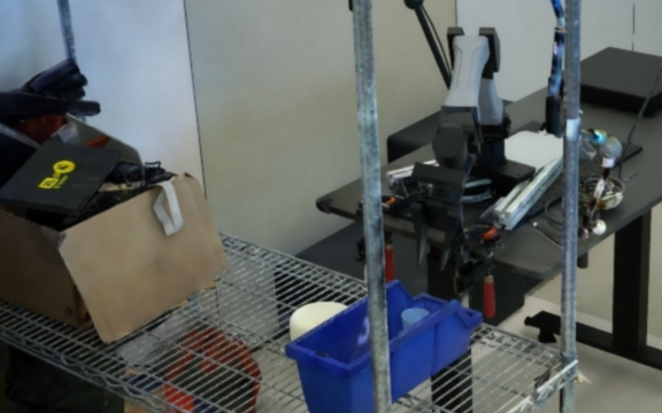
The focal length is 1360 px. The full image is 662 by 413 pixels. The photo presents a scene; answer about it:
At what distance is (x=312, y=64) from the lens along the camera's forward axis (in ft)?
12.560

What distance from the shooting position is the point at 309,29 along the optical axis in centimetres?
378.6

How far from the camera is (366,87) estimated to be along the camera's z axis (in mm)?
1756

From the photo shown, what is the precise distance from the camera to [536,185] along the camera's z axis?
2859mm

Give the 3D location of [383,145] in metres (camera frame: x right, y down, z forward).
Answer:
(0.161, -0.189, 4.163)

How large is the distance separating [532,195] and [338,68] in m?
1.183

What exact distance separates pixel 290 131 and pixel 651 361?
3.855ft

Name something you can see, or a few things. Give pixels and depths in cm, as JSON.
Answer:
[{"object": "black box", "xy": [87, 166], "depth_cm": 266.7}]

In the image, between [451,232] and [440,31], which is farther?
[440,31]

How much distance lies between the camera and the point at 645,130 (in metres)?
3.252

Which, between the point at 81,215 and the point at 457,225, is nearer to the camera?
the point at 457,225

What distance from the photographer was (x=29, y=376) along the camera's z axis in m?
2.917

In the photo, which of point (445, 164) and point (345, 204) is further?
point (345, 204)

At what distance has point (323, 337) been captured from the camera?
2267 millimetres

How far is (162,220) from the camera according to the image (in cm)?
264.5

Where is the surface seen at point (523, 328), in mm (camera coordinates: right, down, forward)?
(555, 353, 3899)

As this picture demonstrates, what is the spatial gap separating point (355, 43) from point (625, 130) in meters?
1.669

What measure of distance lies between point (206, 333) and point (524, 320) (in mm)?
922
